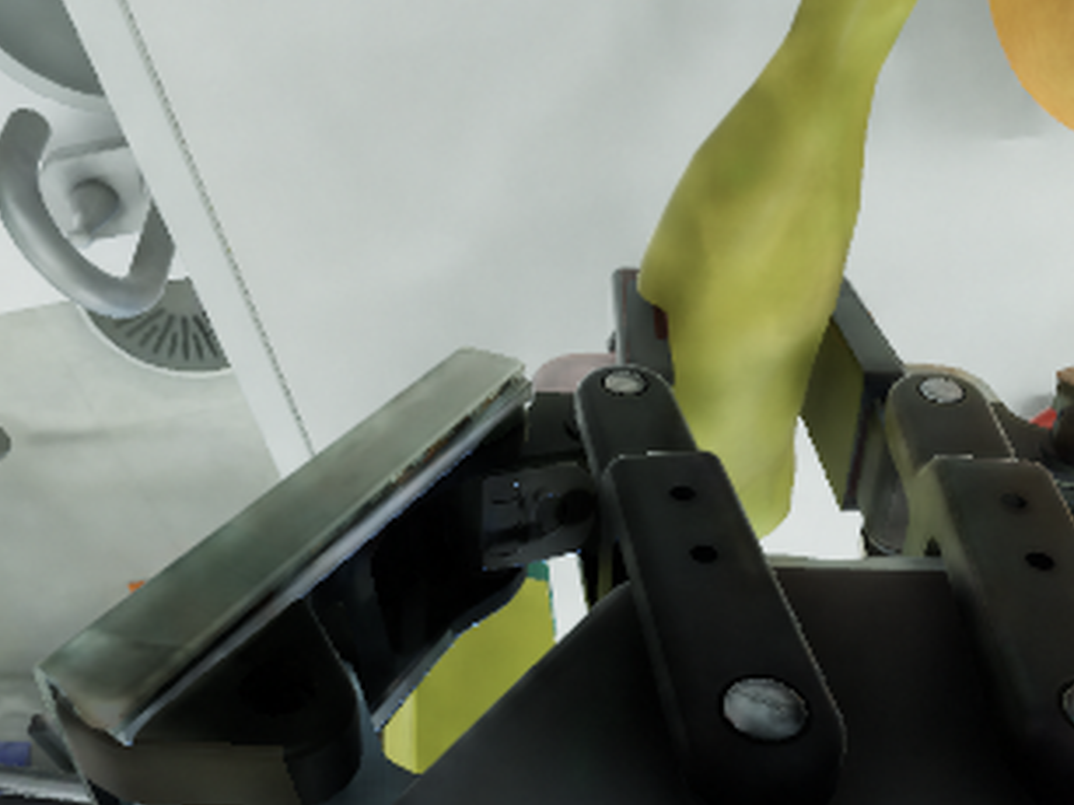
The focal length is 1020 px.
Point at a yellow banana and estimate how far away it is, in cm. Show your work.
Position in the image: (743, 264)
Endpoints: (672, 195), (850, 241)
Apparent size = sqrt((850 - 672)^2 + (241 - 195)^2) = 184 px
Physical size ≈ 2.6 cm
Depth = focal length * physical size / apparent size = 1020 * 2.6 / 184 = 14.4 cm
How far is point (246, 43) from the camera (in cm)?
17.8
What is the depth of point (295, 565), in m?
0.090
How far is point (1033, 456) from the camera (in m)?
0.123
